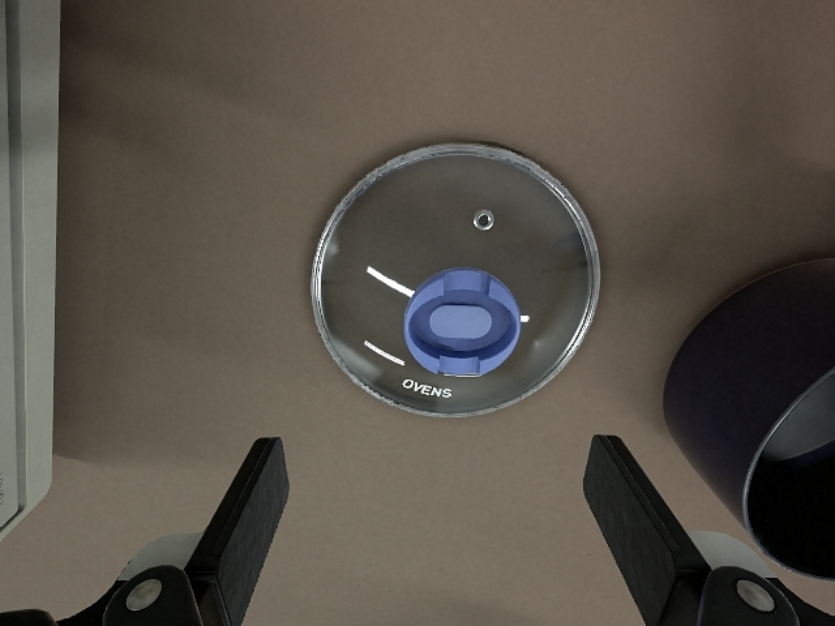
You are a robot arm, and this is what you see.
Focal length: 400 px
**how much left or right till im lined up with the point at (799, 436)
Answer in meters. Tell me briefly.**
0.266m right, more or less.

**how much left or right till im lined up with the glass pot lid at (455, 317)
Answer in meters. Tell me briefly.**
0.015m right, more or less.

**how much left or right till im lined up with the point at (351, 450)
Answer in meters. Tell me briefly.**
0.054m left, more or less.

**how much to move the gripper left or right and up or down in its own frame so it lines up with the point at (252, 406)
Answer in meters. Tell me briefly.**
It's 0.120m left and 0.086m down.

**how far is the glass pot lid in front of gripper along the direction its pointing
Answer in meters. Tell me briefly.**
Approximately 0.089m.

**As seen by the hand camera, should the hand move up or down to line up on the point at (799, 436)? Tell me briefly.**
Shift down, then it points at the point at (799, 436).

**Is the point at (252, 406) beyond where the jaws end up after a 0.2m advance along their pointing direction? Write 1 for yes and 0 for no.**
0

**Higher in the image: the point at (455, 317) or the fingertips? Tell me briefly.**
The point at (455, 317) is higher in the image.

